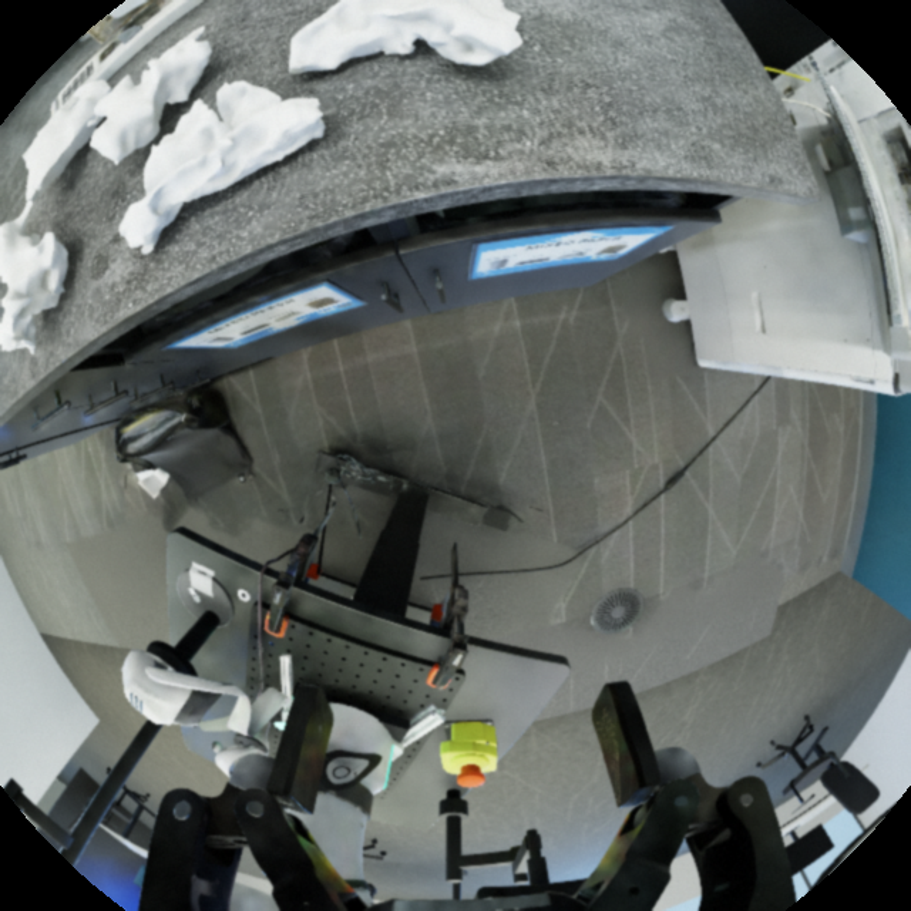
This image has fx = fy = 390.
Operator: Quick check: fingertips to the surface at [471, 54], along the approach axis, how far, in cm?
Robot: Still 20.1 centimetres.
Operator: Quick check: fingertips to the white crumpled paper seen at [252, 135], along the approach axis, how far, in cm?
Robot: Still 18.1 centimetres.
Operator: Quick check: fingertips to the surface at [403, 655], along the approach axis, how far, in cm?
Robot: Still 24.6 centimetres.
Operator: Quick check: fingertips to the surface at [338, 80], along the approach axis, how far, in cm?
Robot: Still 23.6 centimetres.
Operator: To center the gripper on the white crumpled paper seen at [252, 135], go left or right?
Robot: Left, as far as I can tell.
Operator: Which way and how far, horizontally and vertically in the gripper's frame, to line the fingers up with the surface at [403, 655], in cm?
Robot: Shift 7.1 centimetres left and 31.0 centimetres down.
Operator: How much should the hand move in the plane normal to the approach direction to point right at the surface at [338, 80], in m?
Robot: Shift 0.102 metres left and 0.321 metres up.
